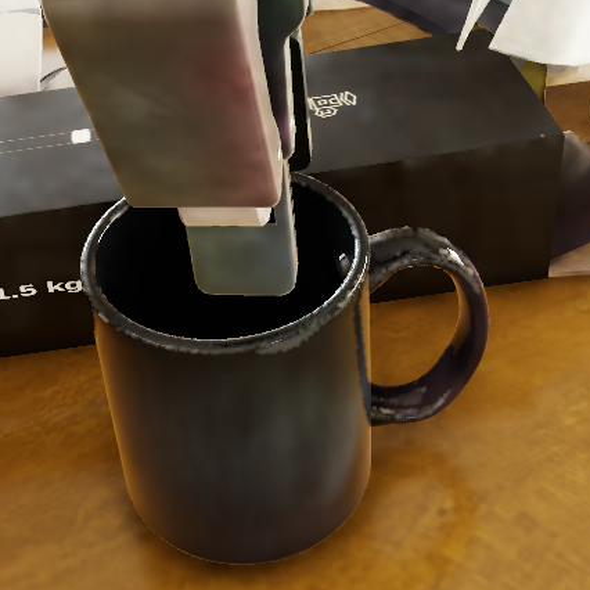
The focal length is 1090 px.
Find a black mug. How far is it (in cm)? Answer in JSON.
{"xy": [266, 452], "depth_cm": 30.2}
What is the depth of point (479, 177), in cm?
39.3
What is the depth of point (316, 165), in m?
0.387
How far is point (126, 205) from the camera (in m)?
0.333
